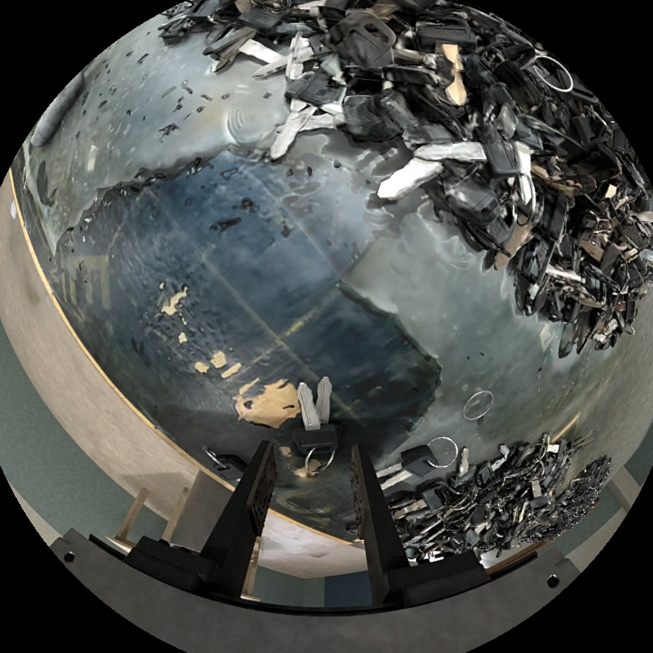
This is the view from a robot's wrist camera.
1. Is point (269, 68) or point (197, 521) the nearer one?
Point (269, 68)
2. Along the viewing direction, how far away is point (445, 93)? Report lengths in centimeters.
About 6.2 cm
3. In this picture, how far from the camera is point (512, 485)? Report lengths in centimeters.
About 16.1 cm
